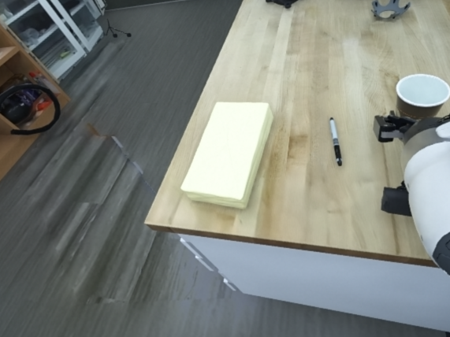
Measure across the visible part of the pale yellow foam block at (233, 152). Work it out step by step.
True size ~ 13.9 cm
Opposite edges: (200, 142), (259, 160)
Size in the image = sqrt((259 - 200)**2 + (160 - 142)**2) = 62 px
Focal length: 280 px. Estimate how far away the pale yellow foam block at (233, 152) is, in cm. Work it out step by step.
Distance = focal length * true size / size in the image = 280 * 13.9 / 62 = 62.8 cm
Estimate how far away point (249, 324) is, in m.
1.173
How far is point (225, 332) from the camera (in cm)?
117.3
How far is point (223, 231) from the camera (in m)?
0.527
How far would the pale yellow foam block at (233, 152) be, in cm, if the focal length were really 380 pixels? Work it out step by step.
Distance = focal length * true size / size in the image = 380 * 13.9 / 62 = 85.2 cm
